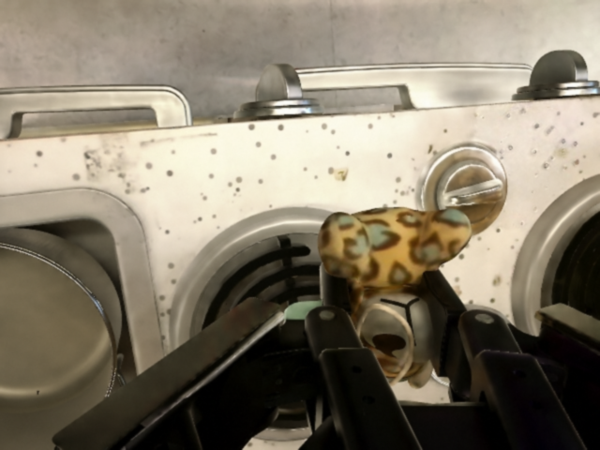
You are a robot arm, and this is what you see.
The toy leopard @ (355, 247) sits 14 cm from the camera.
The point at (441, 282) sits 15 cm from the camera.
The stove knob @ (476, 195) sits 25 cm from the camera.
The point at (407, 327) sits 13 cm from the camera.
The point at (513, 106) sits 26 cm from the camera.
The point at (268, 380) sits 12 cm from the camera.
